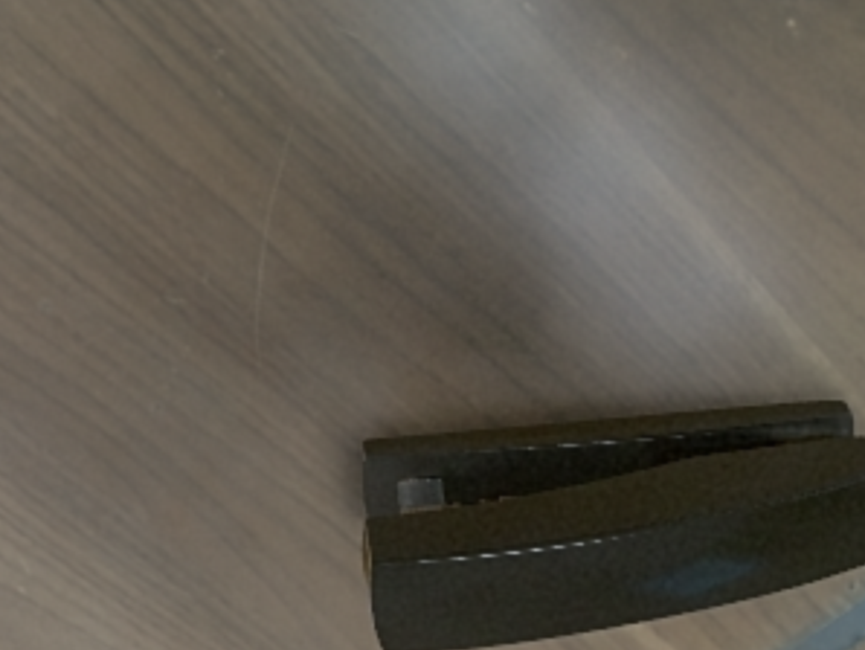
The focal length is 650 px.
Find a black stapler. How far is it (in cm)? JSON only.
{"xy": [715, 517], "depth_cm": 16.6}
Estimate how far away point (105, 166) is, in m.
0.190
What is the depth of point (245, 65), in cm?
18.2
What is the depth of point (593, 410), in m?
0.212
